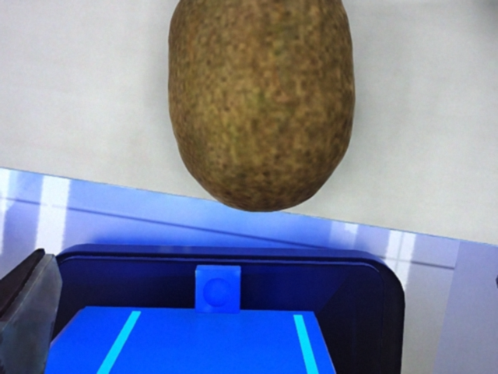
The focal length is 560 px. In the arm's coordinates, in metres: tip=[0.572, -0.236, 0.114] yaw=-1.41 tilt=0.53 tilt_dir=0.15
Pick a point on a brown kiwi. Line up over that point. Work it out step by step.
Brown kiwi: at (261, 93)
Going straight down, the gripper lands at: (256, 209)
Offset right in the image ~ 0.001 m
Offset up in the image ~ 0.030 m
Image right, in the arm's axes = (cos(yaw), sin(yaw)) = (cos(-1.41), sin(-1.41)) = (0.160, -0.987)
Image up, in the arm's axes = (-sin(yaw), cos(yaw)) = (0.987, 0.160)
Move = offset right * image right + offset up * image up = 0.001 * (0.160, -0.987) + 0.030 * (0.987, 0.160) = (0.030, 0.004) m
Goal = tip + move = (0.572, -0.236) + (0.030, 0.004) = (0.602, -0.232) m
Length of the move = sqrt(0.030**2 + 0.004**2) = 0.030 m
Lined up before moving (within 0.02 m)? 0.030 >= 0.02, so no
